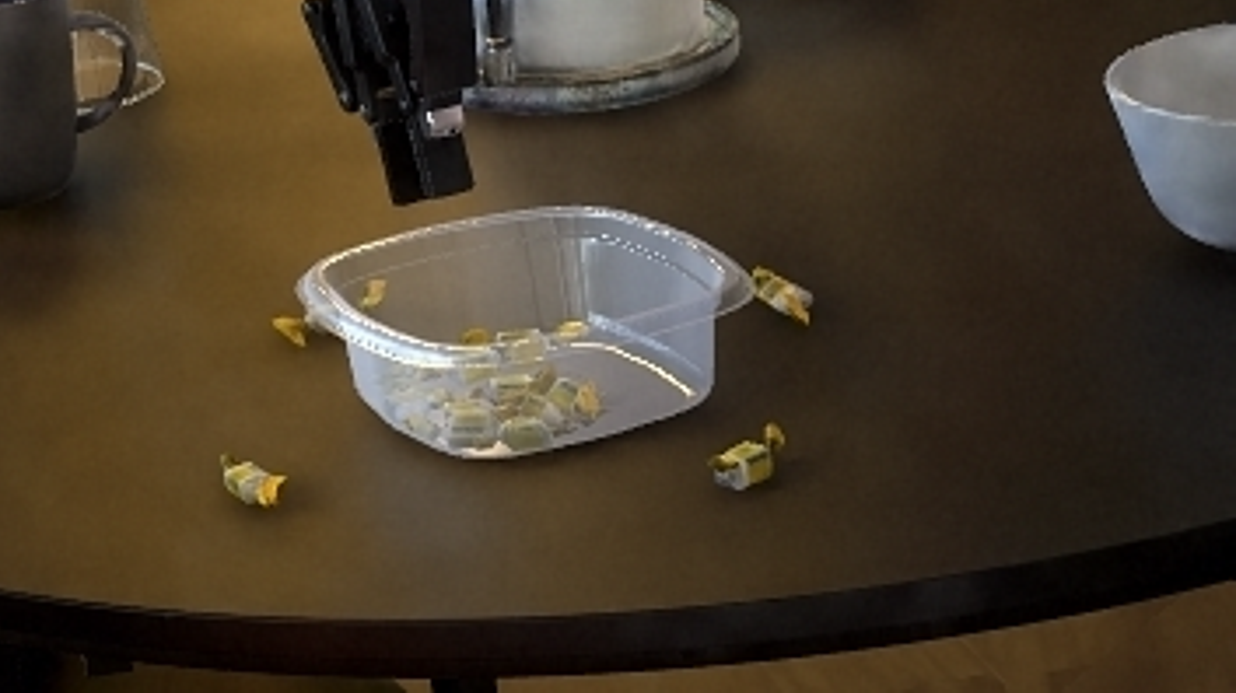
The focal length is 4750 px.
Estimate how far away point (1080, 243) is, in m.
2.149
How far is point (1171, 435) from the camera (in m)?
1.910
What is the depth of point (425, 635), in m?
1.818
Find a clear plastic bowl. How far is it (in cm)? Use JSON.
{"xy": [649, 302], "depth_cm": 206.8}
